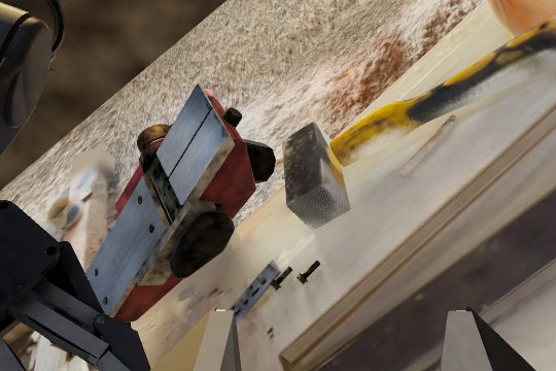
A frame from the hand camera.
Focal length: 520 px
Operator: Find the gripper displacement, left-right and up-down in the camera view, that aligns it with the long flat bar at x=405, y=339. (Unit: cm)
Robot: 5.1 right, 16.4 down
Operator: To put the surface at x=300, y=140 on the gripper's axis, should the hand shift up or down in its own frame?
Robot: down
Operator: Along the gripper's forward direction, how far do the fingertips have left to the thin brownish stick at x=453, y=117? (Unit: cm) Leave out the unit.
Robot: 34.2
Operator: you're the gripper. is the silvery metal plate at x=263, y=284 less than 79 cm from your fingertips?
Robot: yes
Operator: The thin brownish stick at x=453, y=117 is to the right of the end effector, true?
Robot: yes
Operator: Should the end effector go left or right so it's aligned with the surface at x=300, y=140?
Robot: left
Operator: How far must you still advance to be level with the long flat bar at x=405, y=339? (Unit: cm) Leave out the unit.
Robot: 16.7
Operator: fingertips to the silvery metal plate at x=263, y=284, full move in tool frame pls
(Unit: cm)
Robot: 6.6 left, 20.6 down, 27.9 forward
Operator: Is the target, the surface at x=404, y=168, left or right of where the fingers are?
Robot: right
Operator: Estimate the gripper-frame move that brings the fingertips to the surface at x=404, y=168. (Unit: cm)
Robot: 6.5 right, 10.2 down, 31.5 forward
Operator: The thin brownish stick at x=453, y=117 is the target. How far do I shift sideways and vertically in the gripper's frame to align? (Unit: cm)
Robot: 11.1 right, 6.3 down
